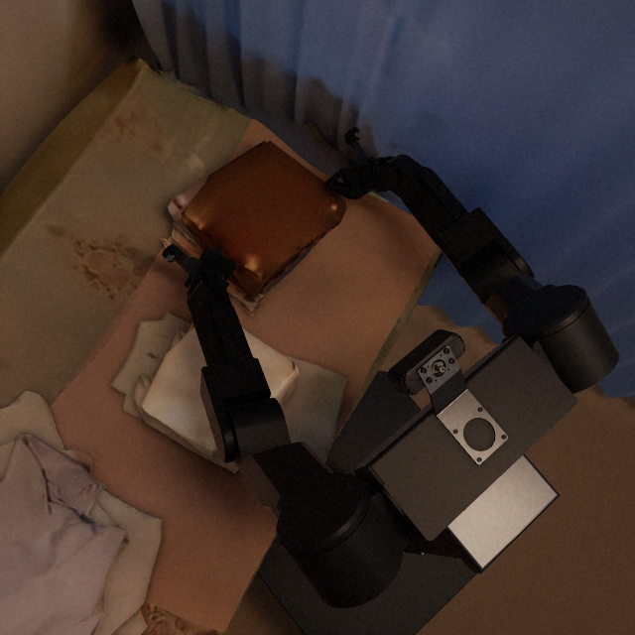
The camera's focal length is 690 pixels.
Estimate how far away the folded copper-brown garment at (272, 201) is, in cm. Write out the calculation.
Physical size: about 27.6 cm
Edges: (220, 248), (309, 169)
Size in the image = sqrt((309 - 220)^2 + (248 - 169)^2) = 119 px
Depth = focal length * physical size / size in the image = 690 * 27.6 / 119 = 160.0 cm
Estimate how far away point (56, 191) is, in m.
1.585
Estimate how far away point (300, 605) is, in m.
1.718
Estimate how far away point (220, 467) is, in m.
1.460
